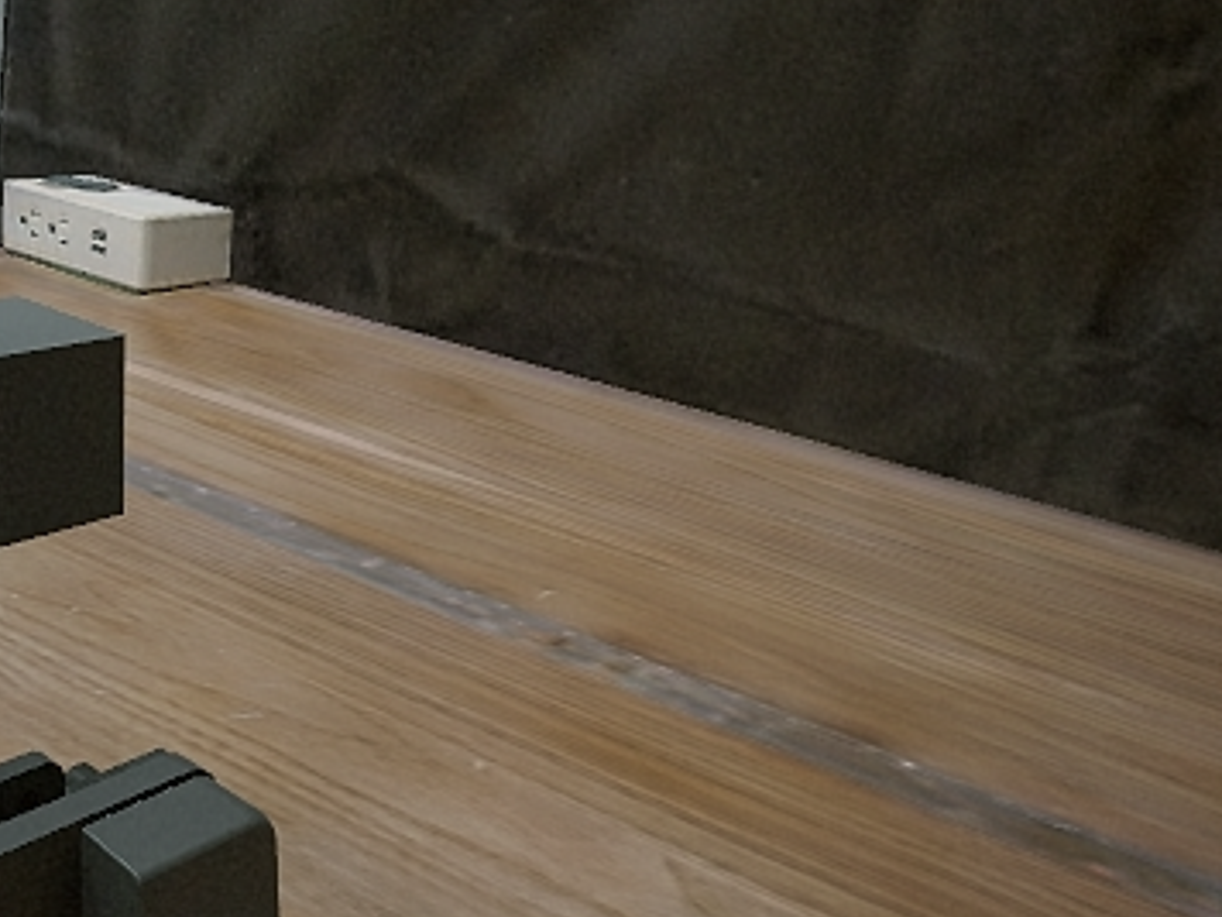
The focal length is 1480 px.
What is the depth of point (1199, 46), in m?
0.577
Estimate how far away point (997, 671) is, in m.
0.474
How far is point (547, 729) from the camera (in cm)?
41.7
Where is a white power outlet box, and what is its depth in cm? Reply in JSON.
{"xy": [94, 248], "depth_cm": 88.0}
